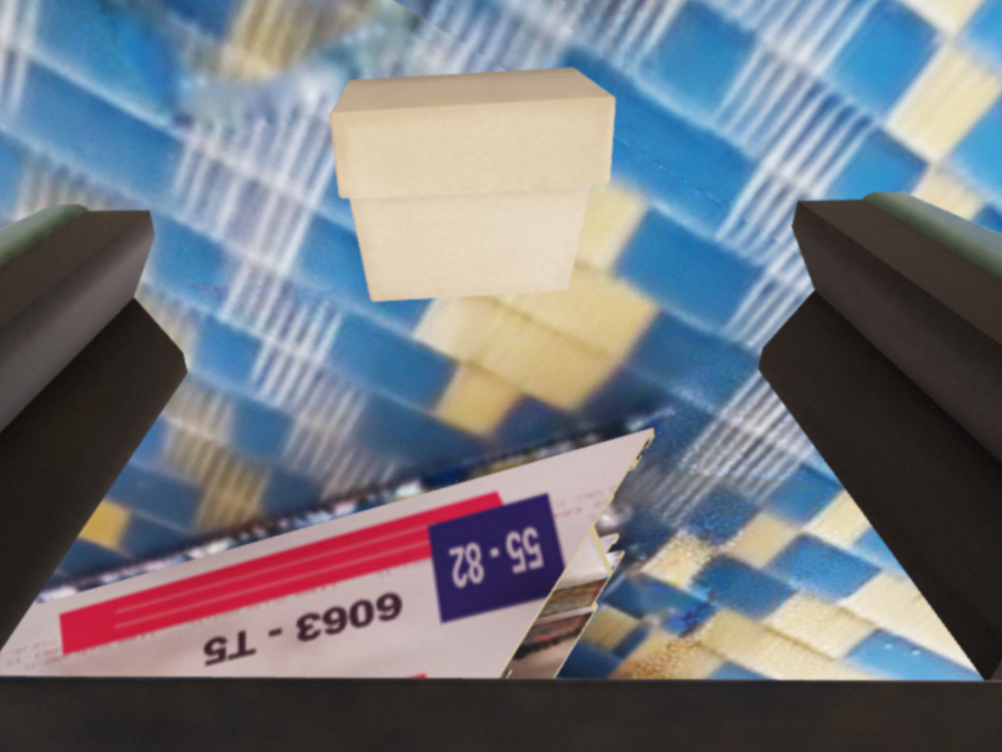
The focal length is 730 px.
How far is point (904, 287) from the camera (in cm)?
6.3
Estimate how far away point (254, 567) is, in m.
0.217
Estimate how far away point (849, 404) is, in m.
0.075
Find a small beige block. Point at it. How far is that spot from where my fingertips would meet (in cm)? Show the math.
Where the fingertips would meet: pixel (468, 256), depth ≈ 10.0 cm
Small beige block: pixel (431, 223), depth ≈ 15.2 cm
Ahead = object depth - fingertip depth = 15.2 - 10.0 = 5.2 cm
Right of the fingertips ≈ -0.6 cm
Down from the fingertips ≈ -2.0 cm
Straight-line distance = sqrt(ahead^2 + right^2 + down^2) = sqrt(5.2^2 + (-0.6)^2 + (-2.0)^2) = 5.6 cm
